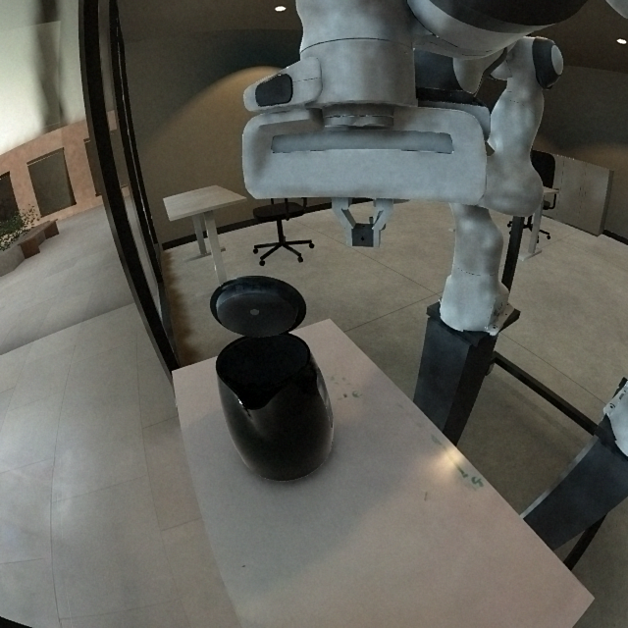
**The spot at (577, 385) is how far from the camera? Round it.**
approx. 52 inches

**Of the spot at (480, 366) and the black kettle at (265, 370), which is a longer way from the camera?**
the spot at (480, 366)

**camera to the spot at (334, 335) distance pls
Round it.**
approx. 29 inches

